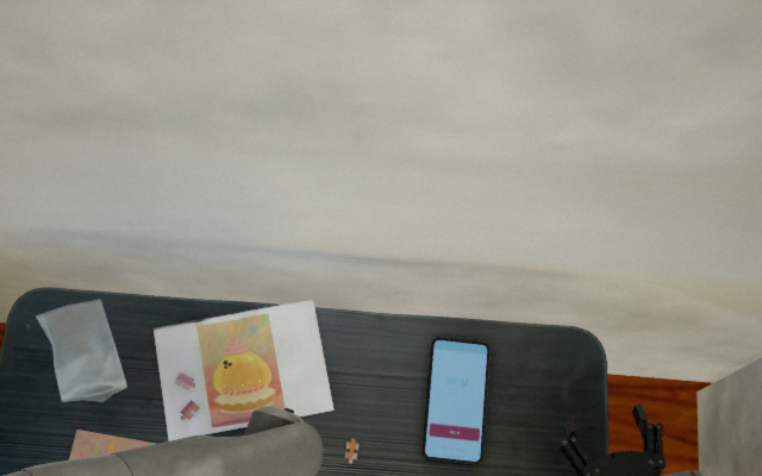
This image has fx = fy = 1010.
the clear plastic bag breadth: 0.08 m
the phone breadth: 0.08 m
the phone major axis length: 0.16 m
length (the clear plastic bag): 0.13 m
